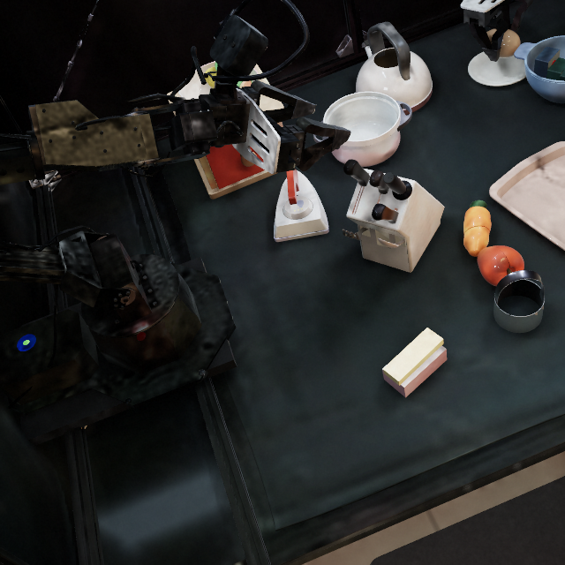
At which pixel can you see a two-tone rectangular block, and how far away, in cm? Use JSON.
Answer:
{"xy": [408, 377], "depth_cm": 75.9}

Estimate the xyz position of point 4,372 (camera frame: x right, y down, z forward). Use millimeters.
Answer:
(-334, 108, 816)

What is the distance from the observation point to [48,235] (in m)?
1.06

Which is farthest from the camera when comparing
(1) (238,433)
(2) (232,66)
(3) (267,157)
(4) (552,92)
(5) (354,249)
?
(4) (552,92)

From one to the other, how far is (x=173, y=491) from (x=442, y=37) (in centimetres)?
88.2

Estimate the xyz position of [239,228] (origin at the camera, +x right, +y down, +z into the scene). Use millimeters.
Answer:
(-63, -80, 998)

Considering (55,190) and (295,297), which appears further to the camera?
(55,190)

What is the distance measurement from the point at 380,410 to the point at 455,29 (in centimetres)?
75.1

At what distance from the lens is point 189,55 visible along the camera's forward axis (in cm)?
110.5

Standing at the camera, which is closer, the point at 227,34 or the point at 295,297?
the point at 227,34

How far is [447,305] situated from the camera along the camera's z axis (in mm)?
837

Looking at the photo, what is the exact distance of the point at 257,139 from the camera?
738mm

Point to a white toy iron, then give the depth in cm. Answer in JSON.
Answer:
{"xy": [299, 204], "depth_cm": 94.9}

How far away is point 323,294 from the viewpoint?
88.9cm

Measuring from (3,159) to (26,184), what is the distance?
1.860 ft

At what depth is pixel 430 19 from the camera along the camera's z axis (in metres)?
1.19

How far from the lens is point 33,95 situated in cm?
106.9

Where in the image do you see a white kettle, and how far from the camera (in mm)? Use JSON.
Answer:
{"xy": [403, 85], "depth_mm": 1044}

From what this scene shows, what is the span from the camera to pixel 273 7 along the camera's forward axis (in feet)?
3.59

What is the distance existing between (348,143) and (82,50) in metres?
0.44
